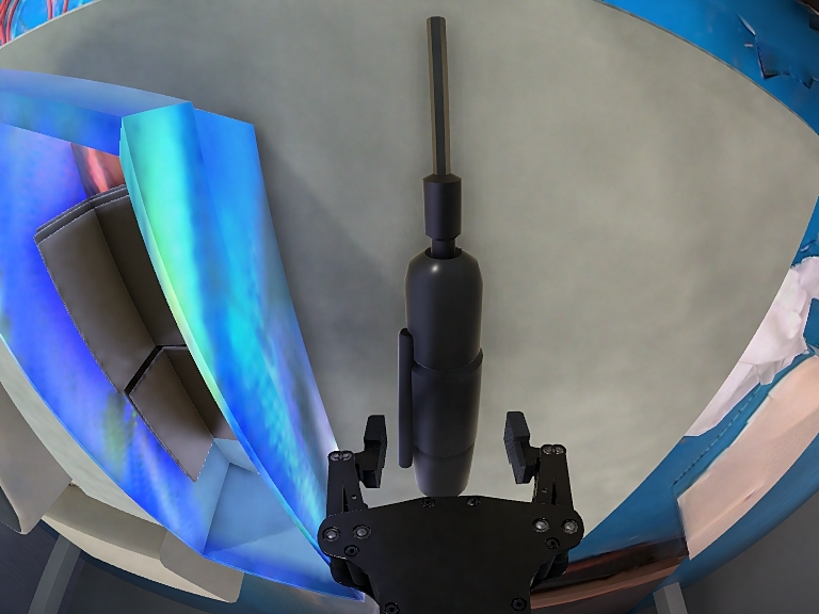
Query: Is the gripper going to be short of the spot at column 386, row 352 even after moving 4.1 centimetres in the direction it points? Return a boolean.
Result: false
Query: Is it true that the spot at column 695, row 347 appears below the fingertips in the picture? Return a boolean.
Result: false
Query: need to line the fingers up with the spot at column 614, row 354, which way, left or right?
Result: right
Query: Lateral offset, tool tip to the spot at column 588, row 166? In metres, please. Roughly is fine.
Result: 0.05 right
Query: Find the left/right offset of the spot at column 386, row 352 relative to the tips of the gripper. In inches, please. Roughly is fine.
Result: 1 left
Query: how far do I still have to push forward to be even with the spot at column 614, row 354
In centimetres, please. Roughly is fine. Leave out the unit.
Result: 3
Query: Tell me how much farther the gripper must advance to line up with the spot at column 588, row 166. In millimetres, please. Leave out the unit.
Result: 9
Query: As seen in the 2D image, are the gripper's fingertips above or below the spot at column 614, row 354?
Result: below
